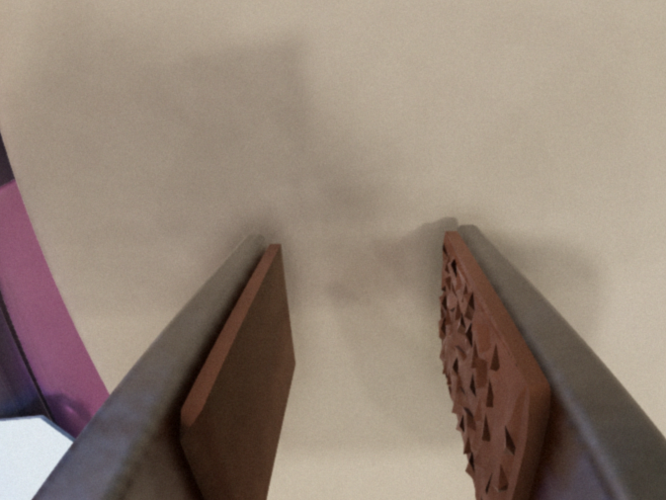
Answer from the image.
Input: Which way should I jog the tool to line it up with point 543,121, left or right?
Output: Relative to the gripper, point 543,121 is on the right.
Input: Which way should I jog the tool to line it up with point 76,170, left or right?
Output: Relative to the gripper, point 76,170 is on the left.
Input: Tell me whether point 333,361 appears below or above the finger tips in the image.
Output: In the image, point 333,361 is below the finger tips.
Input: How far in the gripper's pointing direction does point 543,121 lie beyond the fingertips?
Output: The approach-axis offset between the TCP and point 543,121 is 0.2 in.
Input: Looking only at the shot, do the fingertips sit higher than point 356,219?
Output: No.
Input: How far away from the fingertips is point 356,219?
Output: Straight-line range from the fingertips to point 356,219: 0.6 in.
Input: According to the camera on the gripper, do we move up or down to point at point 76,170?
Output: As shown by the wrist cam, the gripper reaches point 76,170 in aim by moving up.
